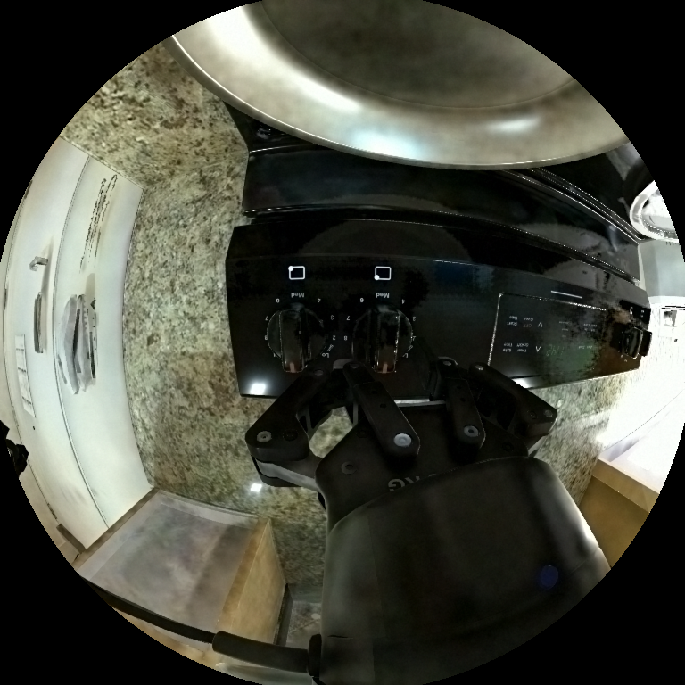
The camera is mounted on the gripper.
* **forward reach from the gripper tips to the stove knob at pixel (375, 319):** 0.019 m
* **the spot at (554, 169) lateral side vs the fingertips:** right
* **the spot at (234, 321) from gripper fingertips:** 0.140 m
* **the spot at (406, 370) L/R of the gripper:** right
* **fingertip plane to the spot at (554, 169):** 0.094 m
* **tool-frame planar end effector move to the stove knob at pixel (375, 319):** 0.008 m left, 0.015 m up
